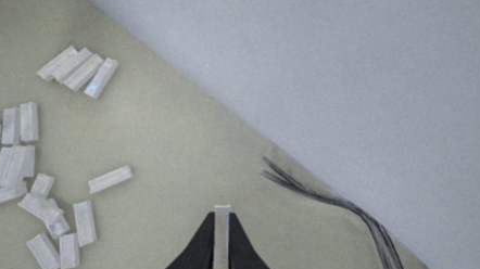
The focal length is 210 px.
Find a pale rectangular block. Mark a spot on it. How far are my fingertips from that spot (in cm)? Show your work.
Where the fingertips would meet: at (221, 222), depth ≈ 10.6 cm
Pale rectangular block: at (61, 60), depth ≈ 15.0 cm
Forward = object depth - fingertip depth = 15.0 - 10.6 = 4.4 cm
Right of the fingertips ≈ -11.7 cm
Down from the fingertips ≈ -9.9 cm
Straight-line distance = √(forward² + right² + down²) = √(4.4² + (-11.7)² + (-9.9)²) = 15.9 cm
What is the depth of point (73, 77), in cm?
14.8
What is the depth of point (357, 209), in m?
0.136
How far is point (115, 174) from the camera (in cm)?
13.6
